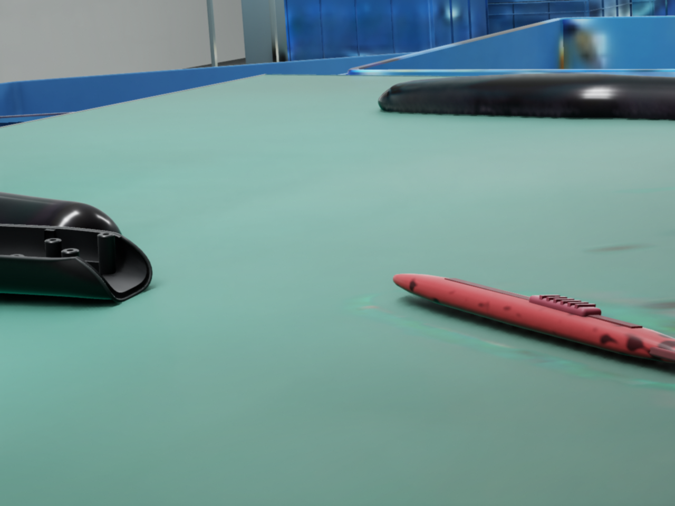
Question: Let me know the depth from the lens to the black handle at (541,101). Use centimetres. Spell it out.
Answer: eighty-two centimetres

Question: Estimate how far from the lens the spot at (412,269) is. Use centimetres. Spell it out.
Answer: fifty centimetres

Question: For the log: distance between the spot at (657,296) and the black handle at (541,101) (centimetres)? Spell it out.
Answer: thirty-eight centimetres

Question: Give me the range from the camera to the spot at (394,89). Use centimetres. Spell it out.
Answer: eighty-seven centimetres

